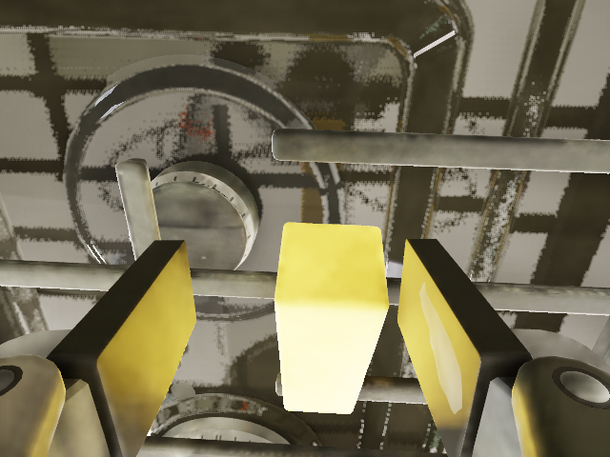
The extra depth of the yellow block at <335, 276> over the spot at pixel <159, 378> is 24 mm.
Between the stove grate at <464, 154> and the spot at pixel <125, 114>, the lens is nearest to the stove grate at <464, 154>.
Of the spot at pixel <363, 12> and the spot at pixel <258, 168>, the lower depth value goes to the spot at pixel <363, 12>.
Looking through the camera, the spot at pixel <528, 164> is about 105 mm away.
